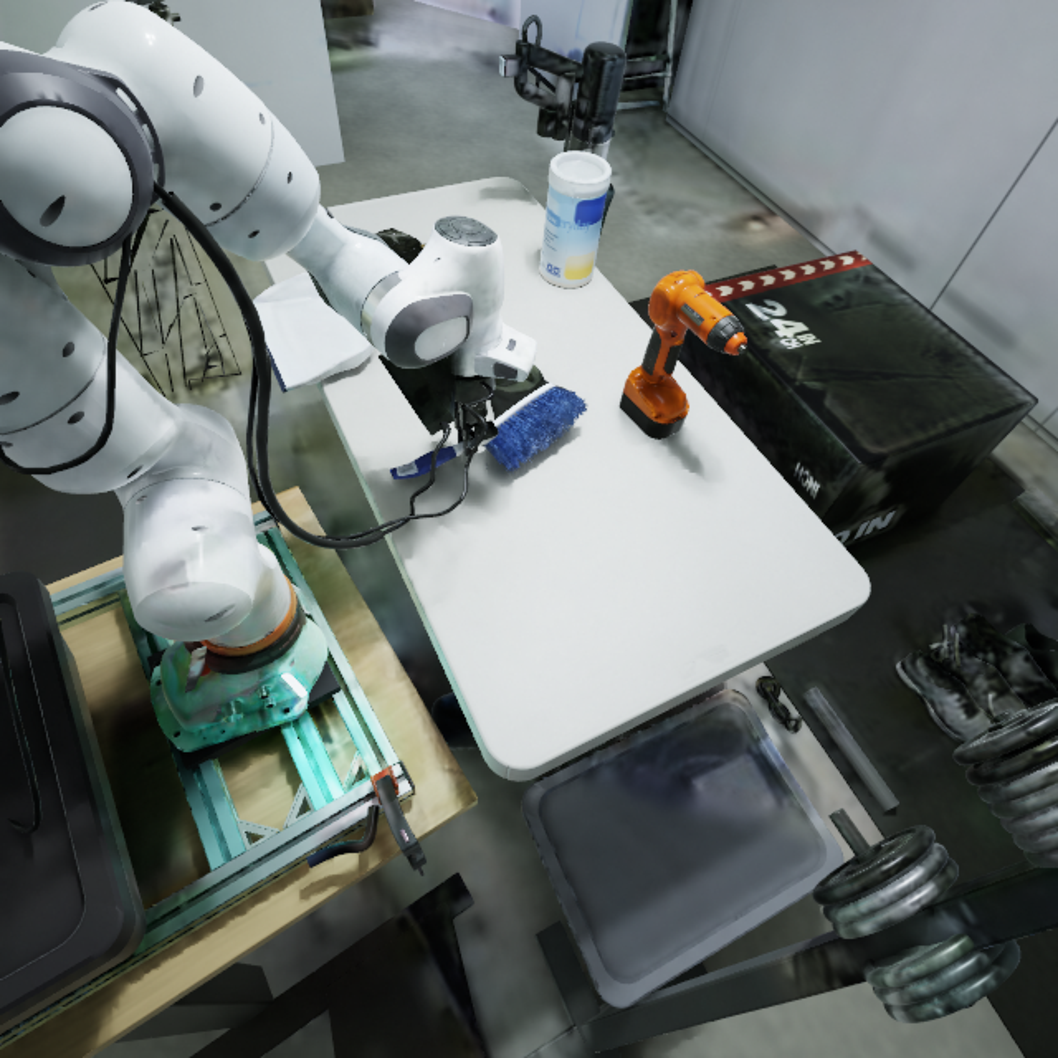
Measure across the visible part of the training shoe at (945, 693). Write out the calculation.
Actual span ≈ 11.2 cm
Edge pixels: (925, 709), (960, 682)
Span in the image = √((960 - 925)² + (709 - 682)²) = 44 px
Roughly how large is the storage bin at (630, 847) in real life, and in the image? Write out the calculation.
Actual span ≈ 55.2 cm
Edge pixels: (561, 907), (786, 766)
Span in the image = √((786 - 561)² + (907 - 766)²) = 266 px
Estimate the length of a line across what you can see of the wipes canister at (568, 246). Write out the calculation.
Actual span ≈ 17.0 cm
Edge pixels: (563, 287), (576, 198)
Span in the image = √((576 - 563)² + (287 - 198)²) = 90 px
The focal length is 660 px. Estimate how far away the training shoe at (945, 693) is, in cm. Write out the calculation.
Distance from the camera = focal length × actual span / span in the image = 660 × 11.2 / 44 = 168.0 cm
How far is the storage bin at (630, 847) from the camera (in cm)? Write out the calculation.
Distance from the camera = focal length × actual span / span in the image = 660 × 55.2 / 266 = 137.0 cm
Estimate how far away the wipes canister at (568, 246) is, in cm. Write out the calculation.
Distance from the camera = focal length × actual span / span in the image = 660 × 17.0 / 90 = 124.7 cm
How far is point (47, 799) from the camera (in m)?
0.667
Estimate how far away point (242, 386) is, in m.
2.266
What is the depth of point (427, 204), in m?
1.422
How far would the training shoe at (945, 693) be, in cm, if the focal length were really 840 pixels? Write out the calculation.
Distance from the camera = focal length × actual span / span in the image = 840 × 11.2 / 44 = 213.8 cm
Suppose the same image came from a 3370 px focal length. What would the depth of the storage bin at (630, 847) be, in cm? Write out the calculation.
Distance from the camera = focal length × actual span / span in the image = 3370 × 55.2 / 266 = 699.3 cm
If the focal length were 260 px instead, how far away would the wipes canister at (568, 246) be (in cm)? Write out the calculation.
Distance from the camera = focal length × actual span / span in the image = 260 × 17.0 / 90 = 49.1 cm
